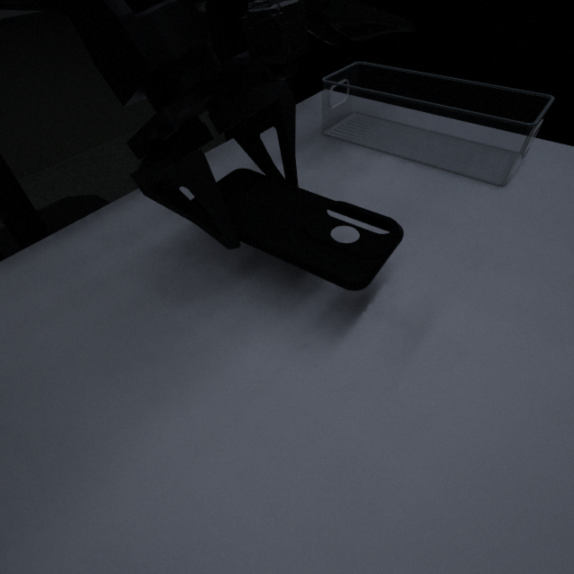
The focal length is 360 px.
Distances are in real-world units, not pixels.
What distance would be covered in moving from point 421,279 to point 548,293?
10.2 cm

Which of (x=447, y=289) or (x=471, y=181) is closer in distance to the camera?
(x=447, y=289)

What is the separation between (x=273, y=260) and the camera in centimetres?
33.6

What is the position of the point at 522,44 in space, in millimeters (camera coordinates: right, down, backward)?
(701, -722, -1077)

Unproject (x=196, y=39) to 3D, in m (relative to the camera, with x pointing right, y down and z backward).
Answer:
(-0.056, -0.154, -0.225)

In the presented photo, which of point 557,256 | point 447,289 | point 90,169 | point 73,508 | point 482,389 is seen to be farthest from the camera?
point 90,169

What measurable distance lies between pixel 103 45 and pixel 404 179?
1.067ft

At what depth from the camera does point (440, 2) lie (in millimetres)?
1111

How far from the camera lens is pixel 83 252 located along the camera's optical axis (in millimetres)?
351

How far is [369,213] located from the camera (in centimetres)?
27.6

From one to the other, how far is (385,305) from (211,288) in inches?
5.80

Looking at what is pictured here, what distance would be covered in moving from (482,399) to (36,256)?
1.310ft

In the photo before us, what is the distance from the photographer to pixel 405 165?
0.452 metres

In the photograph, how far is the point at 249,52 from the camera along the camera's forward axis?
198mm

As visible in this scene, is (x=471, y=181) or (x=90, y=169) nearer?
(x=471, y=181)

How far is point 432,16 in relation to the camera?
45.23 inches

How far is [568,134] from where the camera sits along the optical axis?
3.843ft
